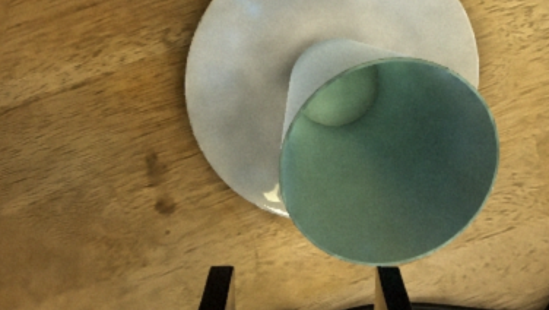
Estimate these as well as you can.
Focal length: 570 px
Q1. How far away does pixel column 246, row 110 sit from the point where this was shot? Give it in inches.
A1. 13.5 in

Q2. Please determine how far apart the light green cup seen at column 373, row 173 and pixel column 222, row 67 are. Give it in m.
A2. 0.105 m

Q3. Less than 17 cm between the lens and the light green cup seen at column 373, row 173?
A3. No

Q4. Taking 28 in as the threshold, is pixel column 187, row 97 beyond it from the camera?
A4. No

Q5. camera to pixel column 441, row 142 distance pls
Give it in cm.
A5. 26.7 cm

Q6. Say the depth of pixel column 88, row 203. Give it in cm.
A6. 36.3 cm

